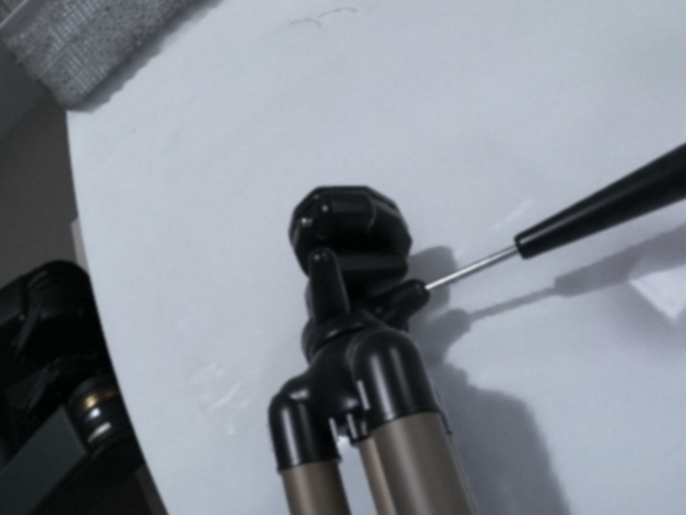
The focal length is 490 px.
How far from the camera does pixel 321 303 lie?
176mm

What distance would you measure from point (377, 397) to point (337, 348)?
0.104 feet

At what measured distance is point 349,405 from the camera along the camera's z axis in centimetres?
15.2

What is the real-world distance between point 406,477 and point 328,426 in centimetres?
4.3

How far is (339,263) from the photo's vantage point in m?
0.20

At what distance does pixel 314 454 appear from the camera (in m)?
0.15

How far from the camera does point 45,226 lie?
63.43 inches

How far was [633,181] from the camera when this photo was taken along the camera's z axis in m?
0.16

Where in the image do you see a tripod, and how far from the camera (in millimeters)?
(345,392), 154 millimeters

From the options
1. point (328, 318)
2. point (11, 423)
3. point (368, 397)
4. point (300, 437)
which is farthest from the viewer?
point (11, 423)

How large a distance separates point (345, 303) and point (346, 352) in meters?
0.03

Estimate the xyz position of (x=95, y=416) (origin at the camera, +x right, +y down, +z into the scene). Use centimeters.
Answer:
(-27.7, 17.0, 47.8)

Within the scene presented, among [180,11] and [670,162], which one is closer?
[670,162]

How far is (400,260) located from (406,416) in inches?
3.43

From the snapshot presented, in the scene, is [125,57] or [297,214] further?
[125,57]

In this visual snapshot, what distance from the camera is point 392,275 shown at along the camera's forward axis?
203 millimetres

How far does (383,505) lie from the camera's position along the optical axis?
142 mm

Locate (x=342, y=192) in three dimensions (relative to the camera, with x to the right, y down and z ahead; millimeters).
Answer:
(0, -26, 193)
